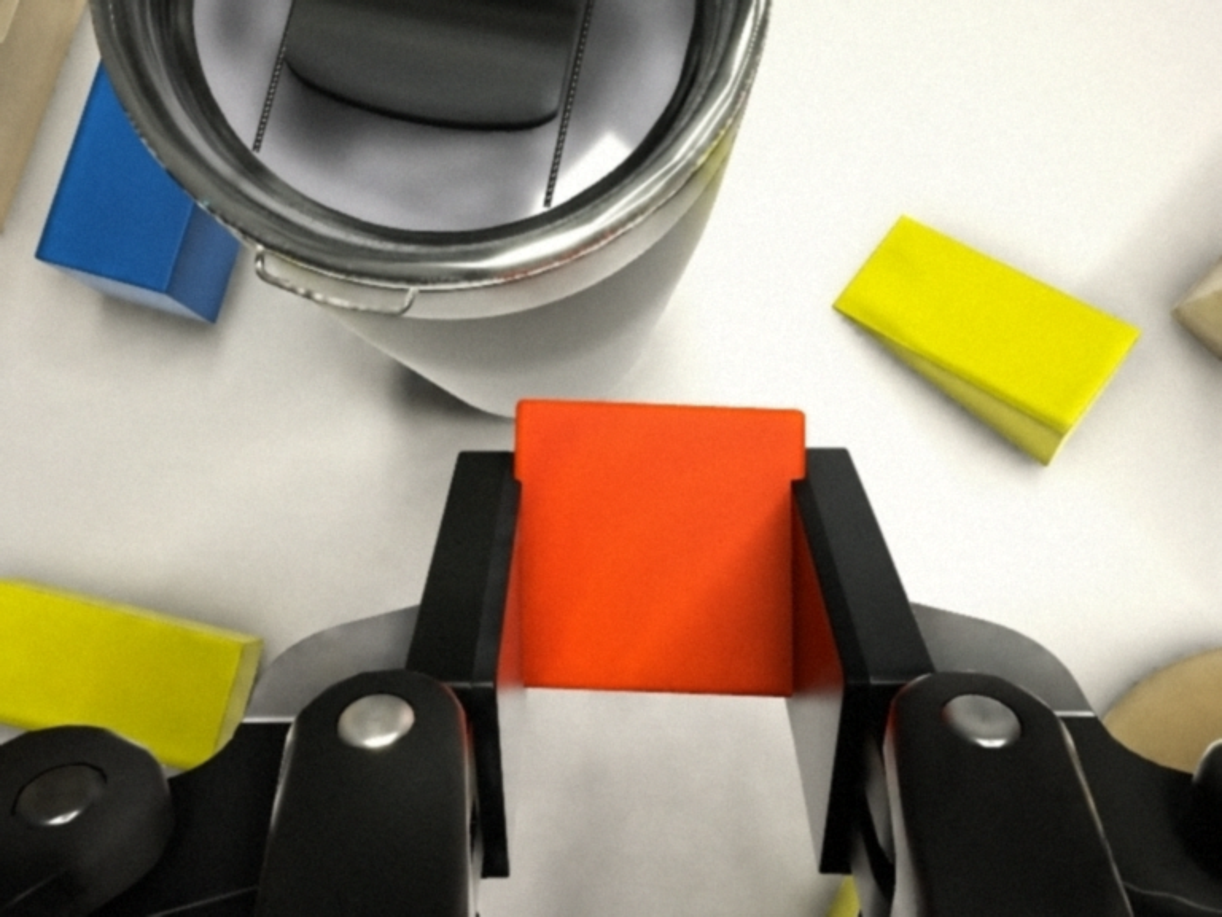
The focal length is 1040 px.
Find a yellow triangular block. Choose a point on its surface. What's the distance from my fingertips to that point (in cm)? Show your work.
Where the fingertips would meet: at (651, 527), depth ≈ 11.5 cm
Yellow triangular block: at (987, 344), depth ≈ 23.6 cm
Ahead = object depth − fingertip depth = 23.6 − 11.5 = 12.1 cm
Right of the fingertips ≈ 8.1 cm
Down from the fingertips ≈ -3.3 cm
Distance = √(ahead² + right² + down²) = √(12.1² + 8.1² + (-3.3)²) = 14.9 cm
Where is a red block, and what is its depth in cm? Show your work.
Position in the image: (662, 511)
Edges: (650, 692), (661, 404)
Apparent size = √((661 − 650)² + (692 − 404)²) = 288 px
Physical size ≈ 2.8 cm
Depth = focal length × physical size ÷ apparent size = 1040 × 2.8 ÷ 288 = 10.1 cm
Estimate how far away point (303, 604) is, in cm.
24.5
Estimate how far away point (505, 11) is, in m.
0.114
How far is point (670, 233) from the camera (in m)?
0.122
